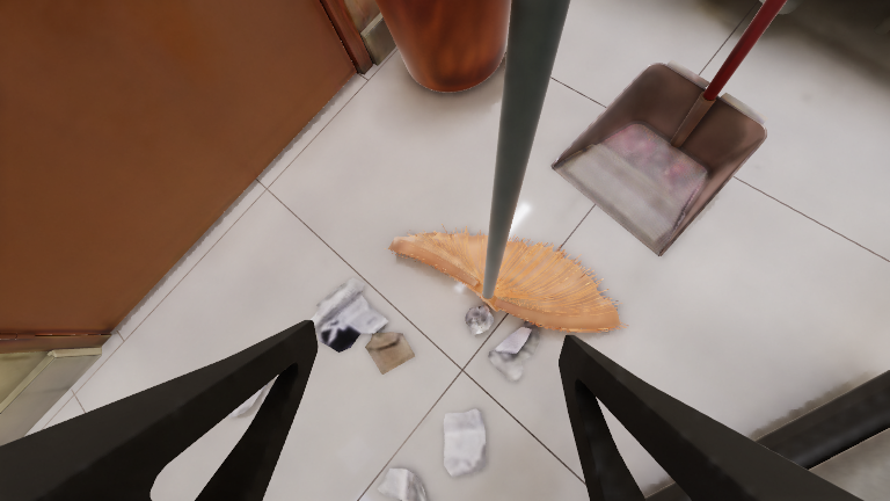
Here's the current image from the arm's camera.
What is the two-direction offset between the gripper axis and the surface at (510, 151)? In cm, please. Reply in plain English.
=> Move the gripper 3.2 centimeters right and 5.5 centimeters up.
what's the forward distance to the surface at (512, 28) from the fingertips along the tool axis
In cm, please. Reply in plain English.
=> The surface at (512, 28) is 3.8 centimeters ahead.
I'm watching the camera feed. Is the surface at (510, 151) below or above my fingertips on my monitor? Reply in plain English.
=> The surface at (510, 151) appears above the fingertips in the photo.
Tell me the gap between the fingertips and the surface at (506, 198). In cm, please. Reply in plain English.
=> The surface at (506, 198) is 11.5 centimeters away.
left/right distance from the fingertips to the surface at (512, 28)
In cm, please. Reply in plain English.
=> Something like 2.3 centimeters right.
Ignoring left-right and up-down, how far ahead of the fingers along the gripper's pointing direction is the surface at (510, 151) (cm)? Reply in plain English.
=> That'd be 7.4 centimeters.
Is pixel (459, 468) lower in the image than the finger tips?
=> Yes.
